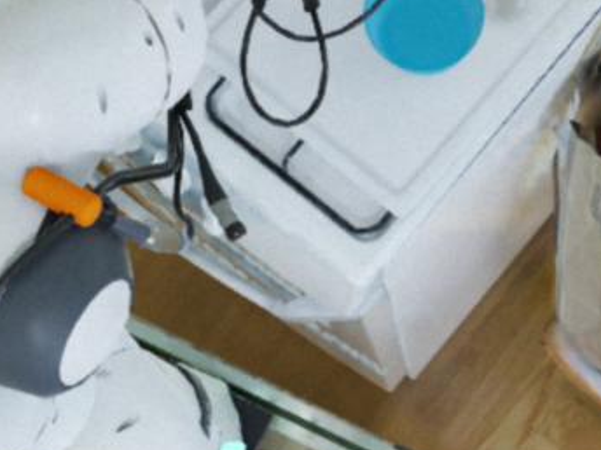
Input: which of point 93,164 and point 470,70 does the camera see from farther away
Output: point 470,70
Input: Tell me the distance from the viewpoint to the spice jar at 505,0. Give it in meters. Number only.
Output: 1.44
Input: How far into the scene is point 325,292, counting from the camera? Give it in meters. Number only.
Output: 1.56
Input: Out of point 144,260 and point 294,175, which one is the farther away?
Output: point 144,260
